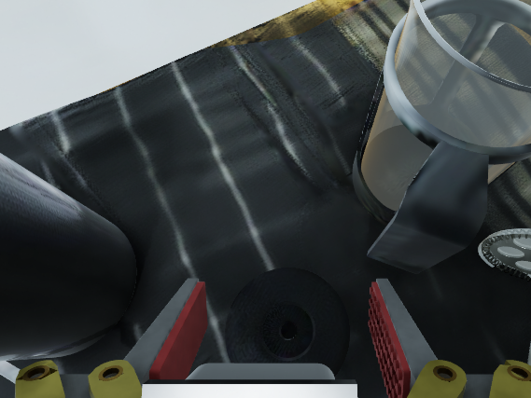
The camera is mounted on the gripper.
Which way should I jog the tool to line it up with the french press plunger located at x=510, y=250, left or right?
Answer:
Right
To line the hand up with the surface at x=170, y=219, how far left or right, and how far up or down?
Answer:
Left: 72 mm; up: 14 mm
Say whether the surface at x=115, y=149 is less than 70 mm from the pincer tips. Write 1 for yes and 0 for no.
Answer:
0
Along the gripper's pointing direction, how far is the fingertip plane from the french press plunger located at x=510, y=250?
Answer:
Approximately 33 mm
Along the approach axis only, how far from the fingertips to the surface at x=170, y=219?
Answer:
Approximately 65 mm
